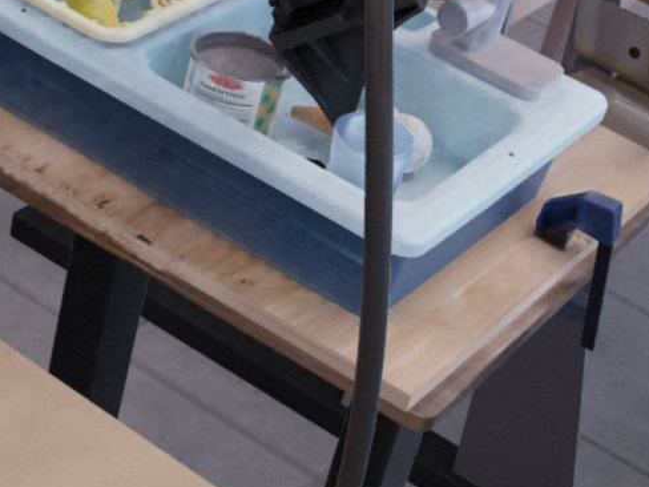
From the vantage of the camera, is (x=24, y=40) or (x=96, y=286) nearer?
(x=24, y=40)

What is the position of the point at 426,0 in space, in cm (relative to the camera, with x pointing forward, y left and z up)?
(113.6, -6.1, 14.5)

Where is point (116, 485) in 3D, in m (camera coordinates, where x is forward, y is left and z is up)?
(1.032, 0.112, -0.130)

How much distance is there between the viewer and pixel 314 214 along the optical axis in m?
1.136

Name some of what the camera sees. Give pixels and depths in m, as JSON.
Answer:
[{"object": "blue clamp", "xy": [549, 229], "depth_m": 1.268}, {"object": "gray toy faucet knob", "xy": [476, 1], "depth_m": 1.239}]

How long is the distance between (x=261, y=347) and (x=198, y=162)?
105.1 centimetres

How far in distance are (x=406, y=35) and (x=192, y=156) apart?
200mm

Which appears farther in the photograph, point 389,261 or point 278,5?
point 278,5

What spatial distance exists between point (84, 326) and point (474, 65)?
0.456 m

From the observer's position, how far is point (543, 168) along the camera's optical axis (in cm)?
128.6

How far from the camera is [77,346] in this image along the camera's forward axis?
1569mm

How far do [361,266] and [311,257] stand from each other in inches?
1.41

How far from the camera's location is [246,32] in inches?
50.99

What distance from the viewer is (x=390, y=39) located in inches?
30.61

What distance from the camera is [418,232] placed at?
1094 mm

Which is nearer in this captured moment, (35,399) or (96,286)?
(35,399)

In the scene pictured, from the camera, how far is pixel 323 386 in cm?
217.7

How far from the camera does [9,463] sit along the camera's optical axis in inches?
40.44
